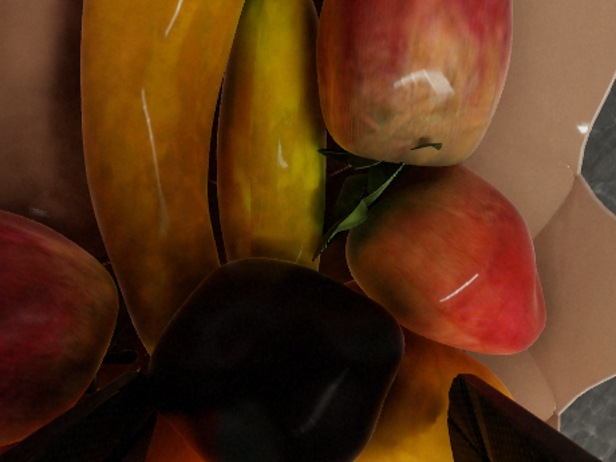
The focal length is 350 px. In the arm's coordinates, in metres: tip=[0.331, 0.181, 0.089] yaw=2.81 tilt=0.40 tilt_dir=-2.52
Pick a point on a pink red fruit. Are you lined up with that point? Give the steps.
Pink red fruit: at (433, 26)
Where the gripper would land: (281, 359)
Gap right in the image ≈ 0.024 m
Gap up in the image ≈ 0.085 m
Image right, in the arm's axes = (cos(yaw), sin(yaw)) = (cos(2.81), sin(2.81)) = (-0.946, 0.326)
Image up, in the arm's axes = (-sin(yaw), cos(yaw)) = (-0.326, -0.946)
Move = gap right · image right + gap up · image up = 0.024 · (-0.946, 0.326) + 0.085 · (-0.326, -0.946) = (-0.050, -0.073) m
Target = tip + move = (0.331, 0.181) + (-0.050, -0.073) = (0.281, 0.108) m
Length of the move = √((-0.050)² + (-0.073)²) = 0.088 m
Lined up (within 0.02 m)? 0.088 ≥ 0.02, so no
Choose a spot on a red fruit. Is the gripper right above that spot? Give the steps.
Red fruit: at (445, 292)
Where the gripper would land: (281, 359)
Gap right in the image ≈ 0.036 m
Gap up in the image ≈ 0.027 m
Image right, in the arm's axes = (cos(yaw), sin(yaw)) = (cos(2.81), sin(2.81)) = (-0.946, 0.326)
Image up, in the arm's axes = (-sin(yaw), cos(yaw)) = (-0.326, -0.946)
Move = gap right · image right + gap up · image up = 0.036 · (-0.946, 0.326) + 0.027 · (-0.326, -0.946) = (-0.043, -0.014) m
Target = tip + move = (0.331, 0.181) + (-0.043, -0.014) = (0.288, 0.167) m
Length of the move = √((-0.043)² + (-0.014)²) = 0.045 m
Lined up (within 0.02 m)? 0.045 ≥ 0.02, so no
